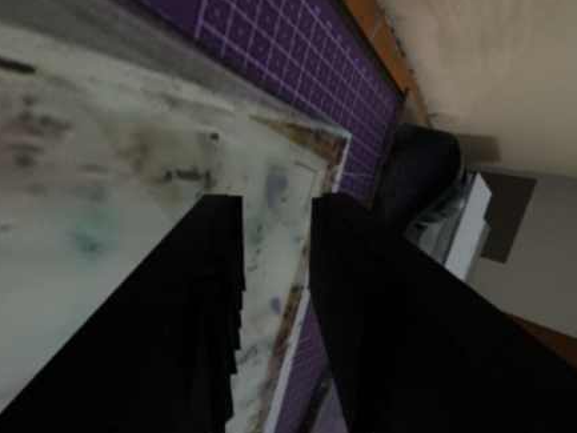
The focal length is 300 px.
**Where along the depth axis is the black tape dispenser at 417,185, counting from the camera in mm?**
202 millimetres

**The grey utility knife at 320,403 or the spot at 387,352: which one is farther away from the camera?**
The grey utility knife at 320,403

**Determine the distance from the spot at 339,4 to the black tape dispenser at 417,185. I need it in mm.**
115 millimetres

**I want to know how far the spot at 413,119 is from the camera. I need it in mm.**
236 millimetres

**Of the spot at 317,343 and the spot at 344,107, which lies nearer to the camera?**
The spot at 344,107

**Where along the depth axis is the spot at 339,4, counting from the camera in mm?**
140 millimetres

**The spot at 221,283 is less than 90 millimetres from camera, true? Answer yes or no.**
Yes

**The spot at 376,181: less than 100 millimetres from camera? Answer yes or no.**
No

